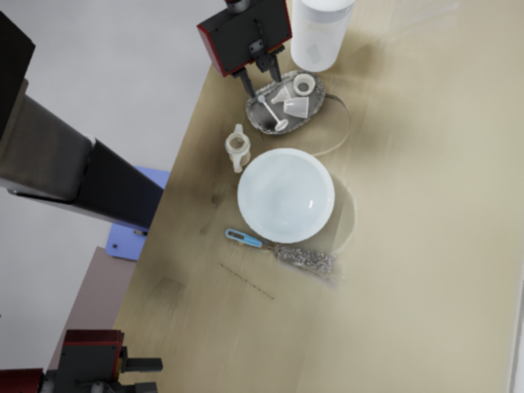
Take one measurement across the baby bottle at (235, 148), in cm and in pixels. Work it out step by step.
Physical span ≈ 4.9 cm
Edges: (227, 152), (249, 143)
Span in pixels = √((249 - 227)² + (152 - 143)²) = 24 px
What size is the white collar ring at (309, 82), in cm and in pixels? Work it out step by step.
Physical span ≈ 5.1 cm
Edges: (294, 84), (315, 84)
Span in pixels = 315 - 294 = 21 px
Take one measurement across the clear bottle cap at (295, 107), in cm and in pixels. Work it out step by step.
Physical span ≈ 5.4 cm
Edges: (284, 107), (307, 107)
Span in pixels = 307 - 284 = 23 px
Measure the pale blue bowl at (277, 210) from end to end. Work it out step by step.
Physical span ≈ 20.4 cm
Edges: (237, 195), (334, 195)
Span in pixels = 334 - 237 = 97 px
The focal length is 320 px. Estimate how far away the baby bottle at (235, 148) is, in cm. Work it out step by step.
Distance from the camera = focal length × physical span / span in pixels = 320 × 4.9 / 24 = 65.3 cm
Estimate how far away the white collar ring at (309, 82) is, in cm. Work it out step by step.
Distance from the camera = focal length × physical span / span in pixels = 320 × 5.1 / 21 = 77.7 cm
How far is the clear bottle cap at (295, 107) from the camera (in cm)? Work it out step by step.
Distance from the camera = focal length × physical span / span in pixels = 320 × 5.4 / 23 = 75.1 cm
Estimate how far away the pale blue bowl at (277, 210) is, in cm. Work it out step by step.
Distance from the camera = focal length × physical span / span in pixels = 320 × 20.4 / 97 = 67.3 cm
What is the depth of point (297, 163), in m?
0.72
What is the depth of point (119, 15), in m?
1.73
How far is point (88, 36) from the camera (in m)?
1.70
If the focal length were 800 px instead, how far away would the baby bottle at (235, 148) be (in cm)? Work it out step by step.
Distance from the camera = focal length × physical span / span in pixels = 800 × 4.9 / 24 = 163.3 cm
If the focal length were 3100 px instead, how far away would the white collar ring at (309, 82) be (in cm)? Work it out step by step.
Distance from the camera = focal length × physical span / span in pixels = 3100 × 5.1 / 21 = 752.9 cm
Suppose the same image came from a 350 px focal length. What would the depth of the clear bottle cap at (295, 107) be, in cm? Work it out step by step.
Distance from the camera = focal length × physical span / span in pixels = 350 × 5.4 / 23 = 82.2 cm
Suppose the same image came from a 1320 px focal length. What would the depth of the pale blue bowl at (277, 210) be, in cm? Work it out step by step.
Distance from the camera = focal length × physical span / span in pixels = 1320 × 20.4 / 97 = 277.6 cm
